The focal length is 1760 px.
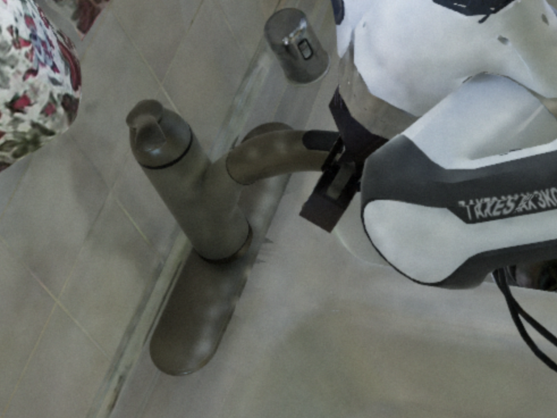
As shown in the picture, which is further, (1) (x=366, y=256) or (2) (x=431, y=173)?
(1) (x=366, y=256)

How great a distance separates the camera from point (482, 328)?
4.818 ft

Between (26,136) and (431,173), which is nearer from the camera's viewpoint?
(431,173)

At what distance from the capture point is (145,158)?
1425 mm

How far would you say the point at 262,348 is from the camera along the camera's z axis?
151.1 centimetres

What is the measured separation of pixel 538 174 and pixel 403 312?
59.2 centimetres

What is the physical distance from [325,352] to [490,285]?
173 millimetres

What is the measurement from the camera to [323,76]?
5.379ft

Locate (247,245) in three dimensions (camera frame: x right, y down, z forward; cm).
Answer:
(-2.7, 3.2, 154.7)

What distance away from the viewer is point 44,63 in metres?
1.236

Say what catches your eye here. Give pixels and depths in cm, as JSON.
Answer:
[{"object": "silver air gap cap", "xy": [287, 32], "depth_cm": 159.5}, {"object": "faucet", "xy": [218, 220], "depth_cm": 149.1}]

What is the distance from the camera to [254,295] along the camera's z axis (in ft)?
5.004

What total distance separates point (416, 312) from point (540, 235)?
1.813 ft

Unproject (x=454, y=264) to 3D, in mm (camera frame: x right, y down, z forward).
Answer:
(102, 32, 1018)

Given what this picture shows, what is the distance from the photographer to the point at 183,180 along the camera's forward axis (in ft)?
4.744

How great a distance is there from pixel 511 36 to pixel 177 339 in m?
0.581

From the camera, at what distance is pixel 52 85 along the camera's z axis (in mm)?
1242

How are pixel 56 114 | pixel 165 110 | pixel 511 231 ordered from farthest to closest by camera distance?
1. pixel 165 110
2. pixel 56 114
3. pixel 511 231
